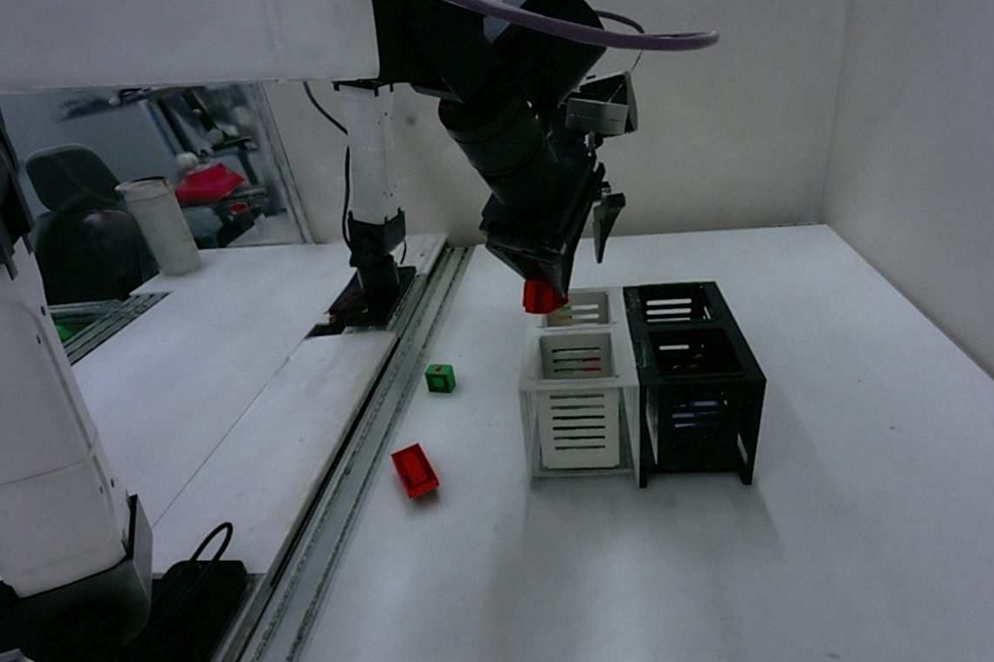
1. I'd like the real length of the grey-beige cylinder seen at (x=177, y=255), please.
Maybe 0.203 m.
